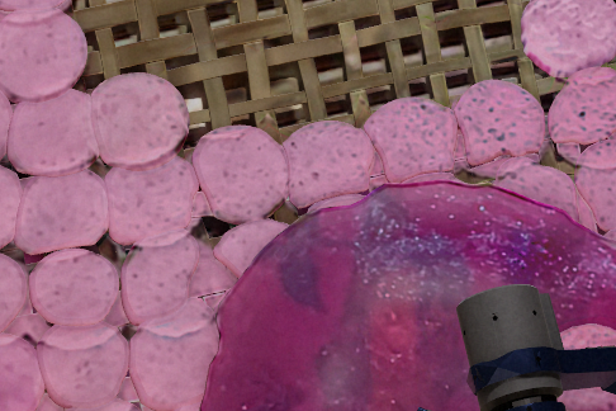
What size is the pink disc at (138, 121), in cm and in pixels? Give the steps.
True size ≈ 7.6 cm
Opposite edges: (94, 129), (188, 113)
Size in pixels = √((188 − 94)² + (129 − 113)²) = 95 px
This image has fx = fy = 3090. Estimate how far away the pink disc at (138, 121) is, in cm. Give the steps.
Depth = focal length × true size ÷ size in pixels = 3090 × 7.6 ÷ 95 = 247.2 cm
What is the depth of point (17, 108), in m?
2.429
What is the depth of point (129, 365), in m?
2.361
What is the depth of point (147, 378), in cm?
235.7
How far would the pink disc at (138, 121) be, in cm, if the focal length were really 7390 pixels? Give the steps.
Depth = focal length × true size ÷ size in pixels = 7390 × 7.6 ÷ 95 = 591.2 cm
